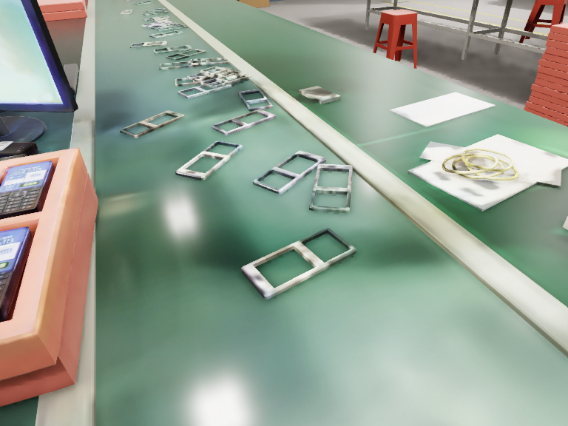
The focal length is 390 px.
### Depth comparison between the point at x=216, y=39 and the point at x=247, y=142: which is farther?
The point at x=216, y=39

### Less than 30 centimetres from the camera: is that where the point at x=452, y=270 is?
Nope

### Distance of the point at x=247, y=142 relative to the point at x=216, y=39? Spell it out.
Eighty-nine centimetres

